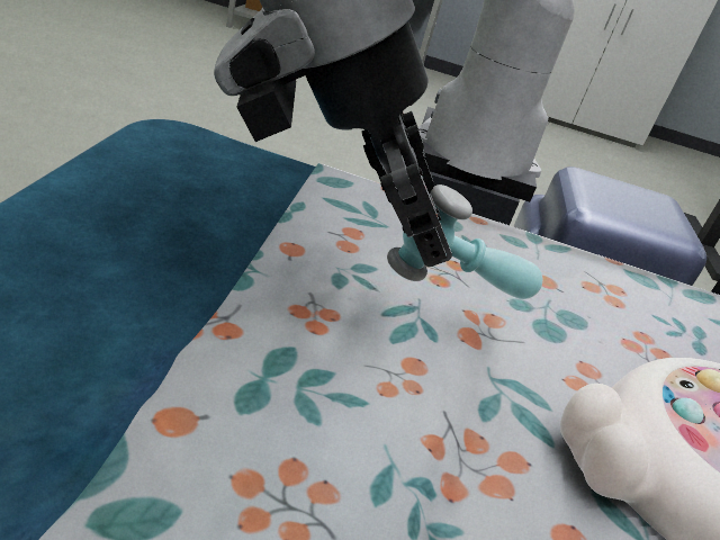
1. depth from camera for the surface at (24,390)
Measure in meters. Just the number.
0.402
2. Given the surface at (118,207) and the surface at (334,358), return the one closer to the camera.
surface at (334,358)
3. Work out which of the light blue toy hammer at (522,285) and the surface at (163,155) is closer to the camera.
light blue toy hammer at (522,285)
4. Find the distance between the surface at (173,195) and the camera. Measure in meters. Just the number.
0.647
5. Am I right that the surface at (200,511) is closer to the camera than the surface at (149,197), or not? (yes/no)
yes
6. Could you work out the distance between the light blue toy hammer at (522,285) and the surface at (173,195)? Measure in meters. Just the number.
0.355
7. Can you estimate how far the surface at (118,207) is from the surface at (24,390)? Measure in meters. Just the number.
0.242
